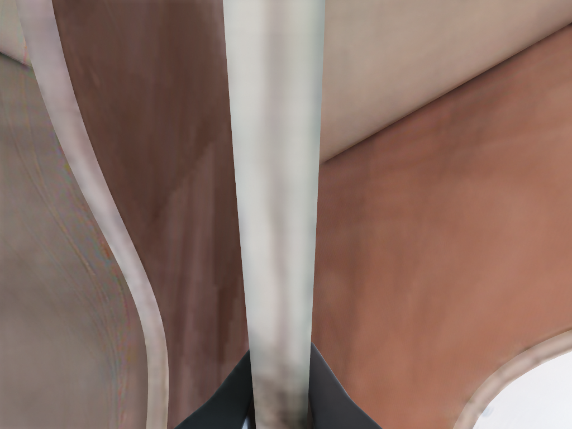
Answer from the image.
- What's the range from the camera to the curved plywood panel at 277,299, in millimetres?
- About 53 millimeters.
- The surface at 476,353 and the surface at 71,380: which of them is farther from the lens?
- The surface at 71,380.
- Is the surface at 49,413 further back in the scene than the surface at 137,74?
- Yes.
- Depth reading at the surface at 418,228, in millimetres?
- About 325 millimeters.
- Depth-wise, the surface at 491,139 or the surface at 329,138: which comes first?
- The surface at 491,139.
